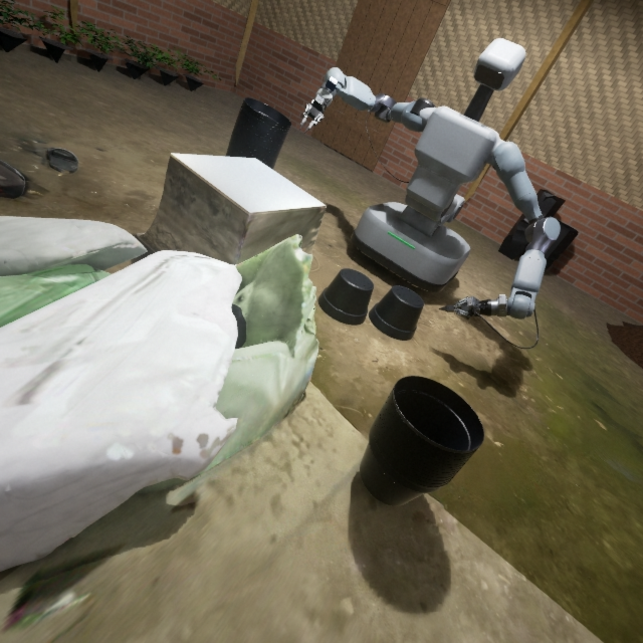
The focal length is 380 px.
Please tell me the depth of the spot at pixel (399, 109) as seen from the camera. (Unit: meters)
About 1.8 meters

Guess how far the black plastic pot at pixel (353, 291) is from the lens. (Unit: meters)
About 1.5 meters

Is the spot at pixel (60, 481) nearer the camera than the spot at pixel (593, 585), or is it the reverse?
The spot at pixel (60, 481)

